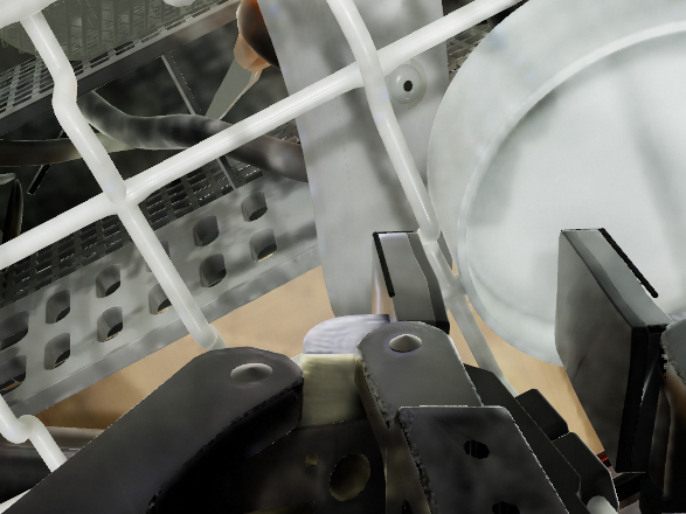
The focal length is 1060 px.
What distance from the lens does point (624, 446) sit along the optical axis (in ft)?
0.463

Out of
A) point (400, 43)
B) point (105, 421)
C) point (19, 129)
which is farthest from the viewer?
point (105, 421)

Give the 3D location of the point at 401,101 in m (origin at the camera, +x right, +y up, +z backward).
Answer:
(0.013, 0.034, -0.227)

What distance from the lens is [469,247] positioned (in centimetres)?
19.5

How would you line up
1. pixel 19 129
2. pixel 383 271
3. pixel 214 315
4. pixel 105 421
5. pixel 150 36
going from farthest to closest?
pixel 105 421, pixel 19 129, pixel 150 36, pixel 214 315, pixel 383 271

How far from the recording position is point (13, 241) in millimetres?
183

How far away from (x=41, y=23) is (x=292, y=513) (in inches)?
4.04

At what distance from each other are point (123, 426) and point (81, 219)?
0.081 metres

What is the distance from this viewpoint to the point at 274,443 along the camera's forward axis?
0.394 ft

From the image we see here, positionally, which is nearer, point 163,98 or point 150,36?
point 150,36

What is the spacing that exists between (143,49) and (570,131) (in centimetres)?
24.2

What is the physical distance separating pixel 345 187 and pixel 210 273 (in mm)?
123

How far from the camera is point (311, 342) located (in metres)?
0.140

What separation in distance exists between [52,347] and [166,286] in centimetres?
15.8

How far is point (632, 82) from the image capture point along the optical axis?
7.03 inches

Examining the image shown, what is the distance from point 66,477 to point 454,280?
0.127m

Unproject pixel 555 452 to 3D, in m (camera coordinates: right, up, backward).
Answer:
(0.038, -0.035, -0.191)

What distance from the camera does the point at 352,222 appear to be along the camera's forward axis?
23.5cm

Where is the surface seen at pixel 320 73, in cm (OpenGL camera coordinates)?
(-0.5, 3.9, -22.1)

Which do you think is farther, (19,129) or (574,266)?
(19,129)

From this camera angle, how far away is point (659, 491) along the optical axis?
138 millimetres

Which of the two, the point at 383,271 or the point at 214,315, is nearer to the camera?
the point at 383,271

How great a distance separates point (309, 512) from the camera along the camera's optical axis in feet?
0.411
